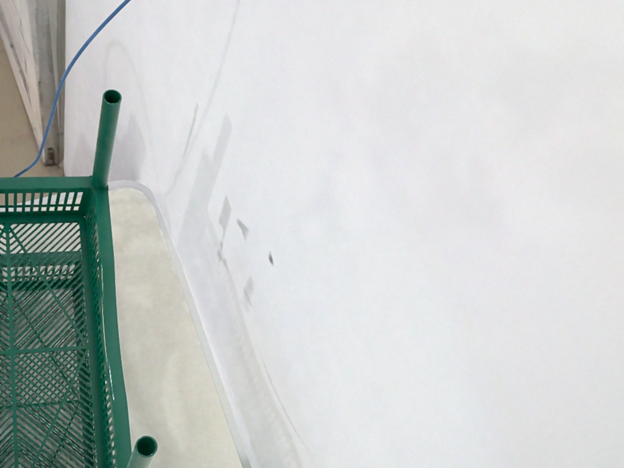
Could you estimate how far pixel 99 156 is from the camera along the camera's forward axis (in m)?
1.15

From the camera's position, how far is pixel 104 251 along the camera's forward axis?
3.856 ft

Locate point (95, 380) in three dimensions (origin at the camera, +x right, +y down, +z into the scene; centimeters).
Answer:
(-25.9, 17.5, 116.1)

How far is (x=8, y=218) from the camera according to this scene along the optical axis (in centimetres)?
122.8

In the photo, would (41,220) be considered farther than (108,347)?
Yes

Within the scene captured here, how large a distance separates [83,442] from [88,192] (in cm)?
35.8

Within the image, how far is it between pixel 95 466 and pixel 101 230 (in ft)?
1.10

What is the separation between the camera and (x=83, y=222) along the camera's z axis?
1253 mm

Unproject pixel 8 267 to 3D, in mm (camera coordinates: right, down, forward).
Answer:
(-373, 42, 1198)

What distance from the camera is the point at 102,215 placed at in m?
1.20

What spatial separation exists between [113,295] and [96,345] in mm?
66

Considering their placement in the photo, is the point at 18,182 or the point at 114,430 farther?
the point at 18,182

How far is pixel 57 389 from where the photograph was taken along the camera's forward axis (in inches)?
45.04

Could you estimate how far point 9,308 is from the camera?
3.852 feet

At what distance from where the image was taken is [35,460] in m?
1.10

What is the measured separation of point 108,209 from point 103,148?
10.1 cm

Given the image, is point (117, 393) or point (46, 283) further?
point (46, 283)
